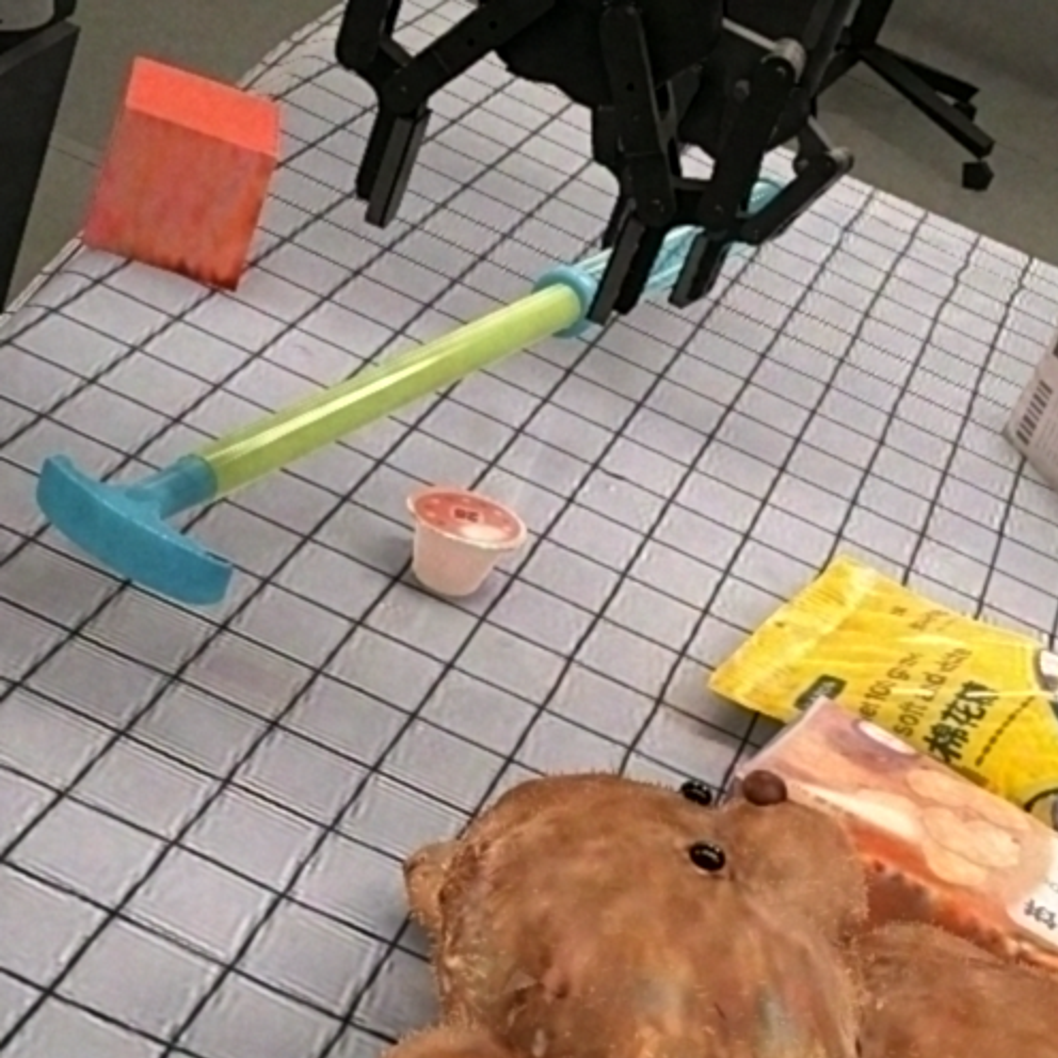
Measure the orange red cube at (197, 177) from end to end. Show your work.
Physical size ≈ 7.1 cm
Edge pixels: (106, 149), (264, 198)
Apparent size = √((264 − 106)² + (198 − 149)²) = 165 px
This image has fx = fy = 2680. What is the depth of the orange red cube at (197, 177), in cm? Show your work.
Depth = focal length × physical size / apparent size = 2680 × 7.1 / 165 = 115.3 cm
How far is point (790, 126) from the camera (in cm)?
121.7
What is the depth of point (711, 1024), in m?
0.757
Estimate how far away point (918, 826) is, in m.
0.975
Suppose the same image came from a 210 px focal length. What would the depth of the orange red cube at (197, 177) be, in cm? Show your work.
Depth = focal length × physical size / apparent size = 210 × 7.1 / 165 = 9.0 cm
